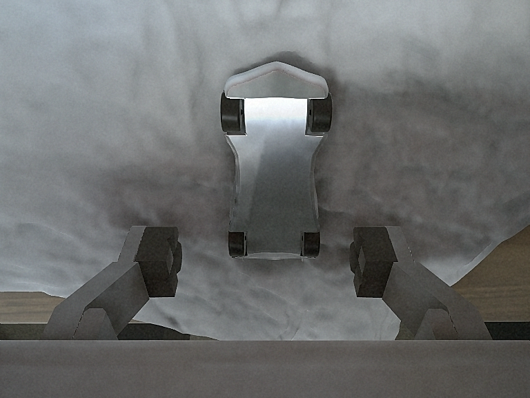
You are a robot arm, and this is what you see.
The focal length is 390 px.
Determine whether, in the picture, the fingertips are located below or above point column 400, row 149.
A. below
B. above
A
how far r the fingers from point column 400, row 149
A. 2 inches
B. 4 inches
A
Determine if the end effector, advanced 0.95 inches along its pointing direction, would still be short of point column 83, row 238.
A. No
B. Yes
A
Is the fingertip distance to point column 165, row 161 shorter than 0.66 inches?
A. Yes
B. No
B
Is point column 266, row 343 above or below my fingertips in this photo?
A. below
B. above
A
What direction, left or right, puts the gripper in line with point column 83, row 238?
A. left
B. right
A
